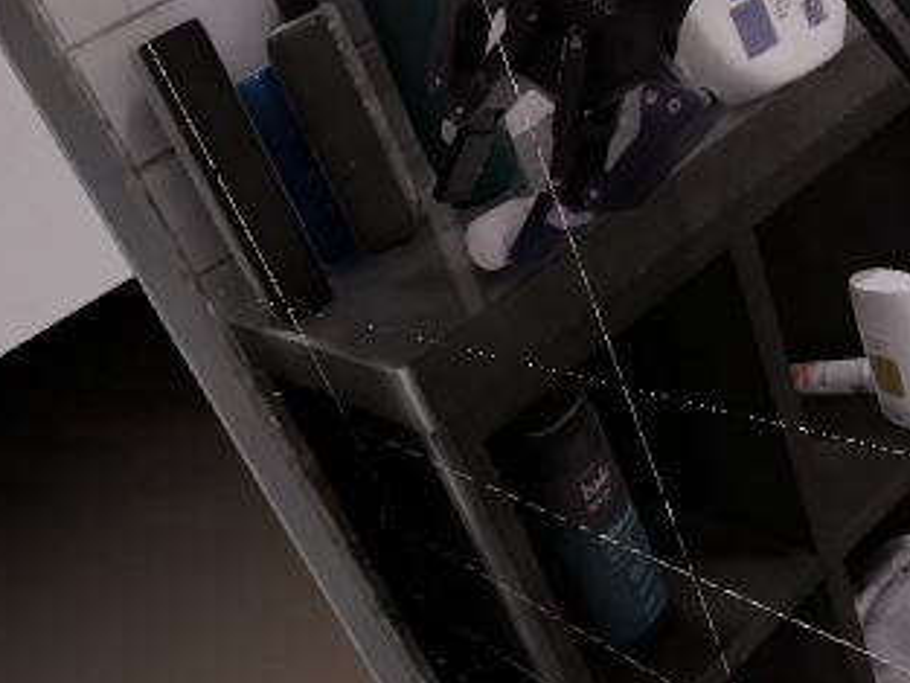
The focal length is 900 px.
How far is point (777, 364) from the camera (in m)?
0.528
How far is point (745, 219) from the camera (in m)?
0.492
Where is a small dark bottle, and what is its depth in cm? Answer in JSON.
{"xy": [341, 82], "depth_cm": 49.9}
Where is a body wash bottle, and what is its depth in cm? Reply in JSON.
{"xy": [620, 603], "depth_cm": 55.9}
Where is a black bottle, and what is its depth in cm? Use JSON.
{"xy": [210, 120], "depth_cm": 46.5}
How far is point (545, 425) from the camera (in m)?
0.514
